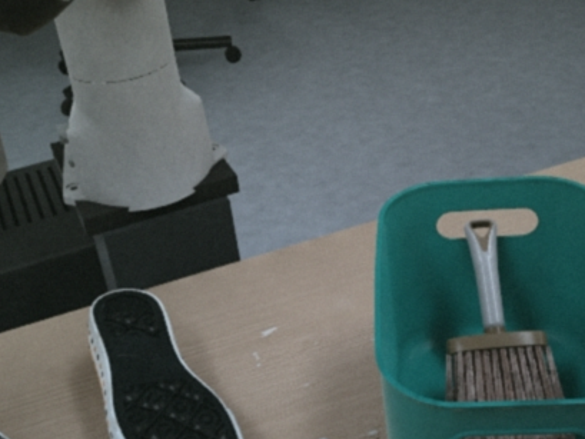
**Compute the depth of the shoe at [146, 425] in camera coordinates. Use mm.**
Around 675 millimeters.

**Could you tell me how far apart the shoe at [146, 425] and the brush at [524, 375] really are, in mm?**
Straight line: 272 millimeters.

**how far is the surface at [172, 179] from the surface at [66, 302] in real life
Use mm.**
Somewhere around 276 millimeters.

